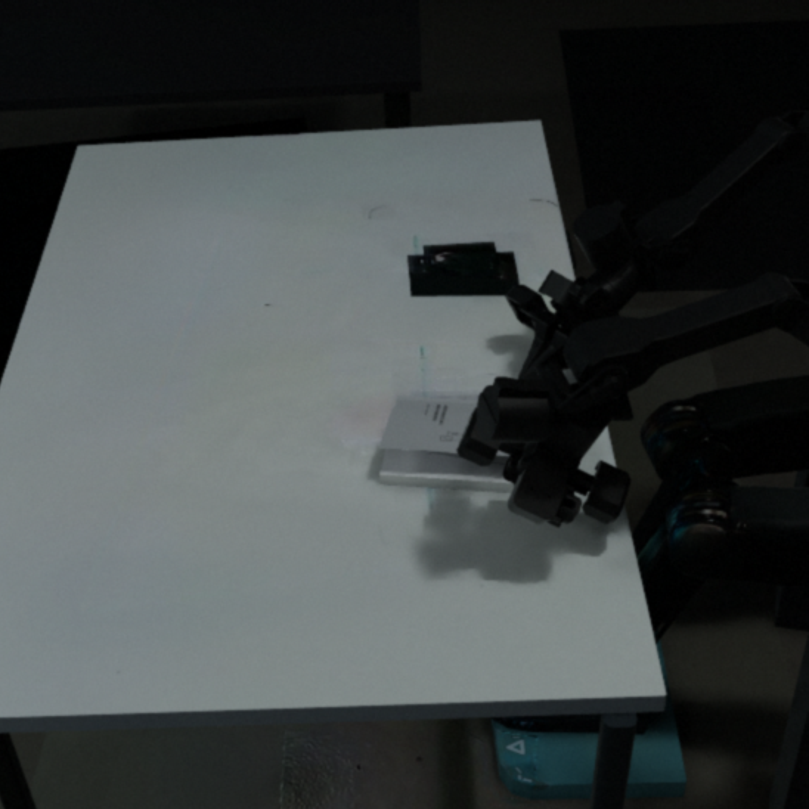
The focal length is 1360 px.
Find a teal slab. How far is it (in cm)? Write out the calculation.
Location: (563, 772)
Opposite edges: (535, 800), (545, 732)
Size in pixels = √((545 − 535)² + (800 − 732)²) = 69 px
True size ≈ 11.1 cm
Distance from the camera = focal length × true size ÷ size in pixels = 1360 × 11.1 ÷ 69 = 218.8 cm
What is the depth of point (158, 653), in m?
1.43
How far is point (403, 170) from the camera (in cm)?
216.0
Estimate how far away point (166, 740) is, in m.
2.27
